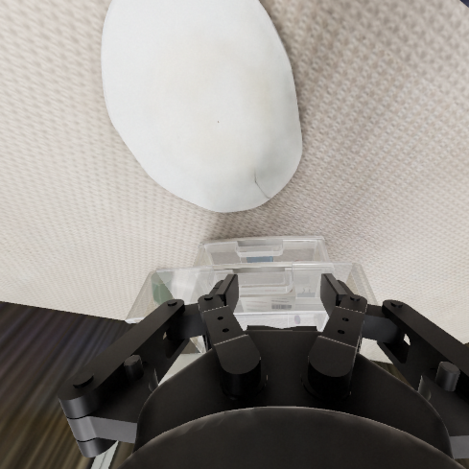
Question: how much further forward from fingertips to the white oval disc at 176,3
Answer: The along-axis distance from the fingertips to the white oval disc works out to 61 millimeters.

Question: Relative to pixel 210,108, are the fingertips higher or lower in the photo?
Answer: The fingertips are lower in the photo.

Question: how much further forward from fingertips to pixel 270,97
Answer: The along-axis distance from the fingertips to pixel 270,97 works out to 95 millimeters.

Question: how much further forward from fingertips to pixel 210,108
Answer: The along-axis distance from the fingertips to pixel 210,108 works out to 98 millimeters.

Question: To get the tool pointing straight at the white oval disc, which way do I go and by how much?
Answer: To center the white oval disc on the tool axis, the gripper moves 84 millimeters to the left and 213 millimeters up.

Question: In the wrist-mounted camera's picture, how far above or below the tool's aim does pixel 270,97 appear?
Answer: Looking through the wrist camera, the vertical separation between the gripper's forward line and pixel 270,97 is 163 millimeters up.

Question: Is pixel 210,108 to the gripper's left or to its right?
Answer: To bring the tool in line with pixel 210,108, nudge it left.

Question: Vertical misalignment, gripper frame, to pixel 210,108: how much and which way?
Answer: The gripper's vertical error to pixel 210,108, expressed in its own frame, is 155 millimeters up.

